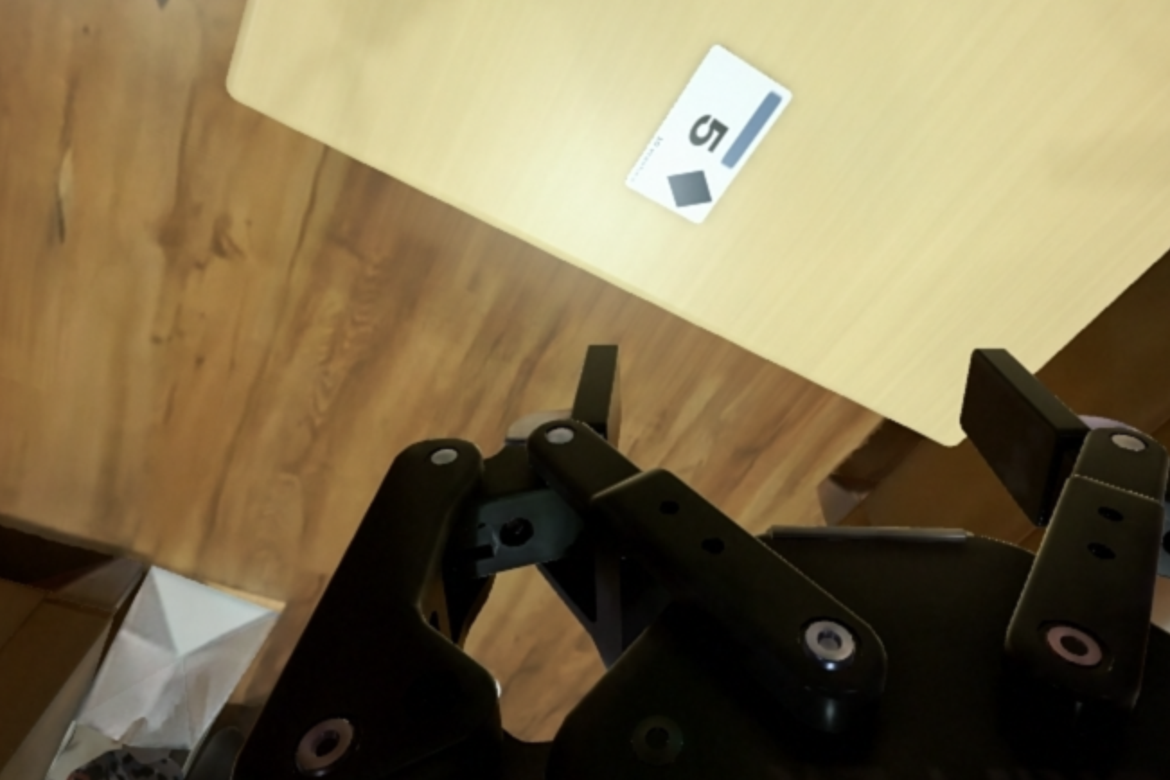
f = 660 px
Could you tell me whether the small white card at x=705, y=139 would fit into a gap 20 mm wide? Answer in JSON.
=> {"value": false}
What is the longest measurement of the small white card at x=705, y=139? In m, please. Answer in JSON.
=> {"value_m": 0.085}
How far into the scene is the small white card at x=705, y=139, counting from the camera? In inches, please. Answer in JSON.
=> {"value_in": 13.6}
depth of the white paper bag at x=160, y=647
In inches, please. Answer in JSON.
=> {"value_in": 43.5}
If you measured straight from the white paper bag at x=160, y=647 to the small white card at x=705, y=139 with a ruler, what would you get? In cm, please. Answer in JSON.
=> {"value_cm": 132.4}
